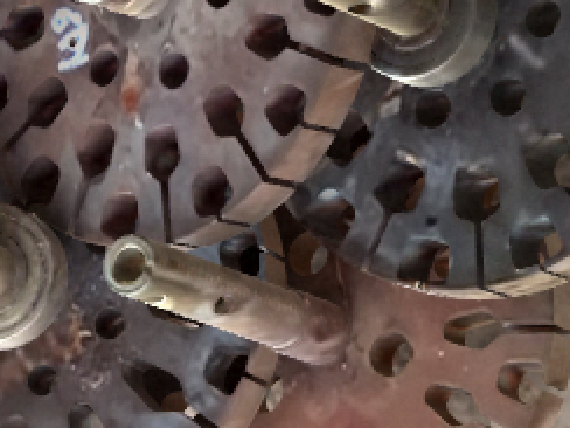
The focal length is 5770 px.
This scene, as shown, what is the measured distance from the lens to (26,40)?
1.625 m

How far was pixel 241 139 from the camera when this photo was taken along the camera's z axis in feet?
4.894

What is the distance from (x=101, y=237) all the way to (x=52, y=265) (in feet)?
0.049

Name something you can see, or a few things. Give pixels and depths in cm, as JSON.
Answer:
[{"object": "black bare stator", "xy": [454, 5], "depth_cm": 147.3}, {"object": "dark grey bare stator", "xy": [52, 302], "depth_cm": 151.8}]

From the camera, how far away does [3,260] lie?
1511mm

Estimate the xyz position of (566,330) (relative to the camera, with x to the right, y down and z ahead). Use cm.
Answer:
(7.4, 3.1, 151.9)

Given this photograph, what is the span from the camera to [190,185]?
1.498 m

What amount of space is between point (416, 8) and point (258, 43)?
51mm

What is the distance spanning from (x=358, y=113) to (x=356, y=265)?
4.3 centimetres

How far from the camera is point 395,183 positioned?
4.984 feet

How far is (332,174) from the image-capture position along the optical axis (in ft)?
4.984

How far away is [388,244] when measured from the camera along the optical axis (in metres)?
1.507

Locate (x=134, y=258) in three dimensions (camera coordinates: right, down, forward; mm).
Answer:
(-38, 11, 1464)

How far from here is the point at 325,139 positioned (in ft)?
4.867
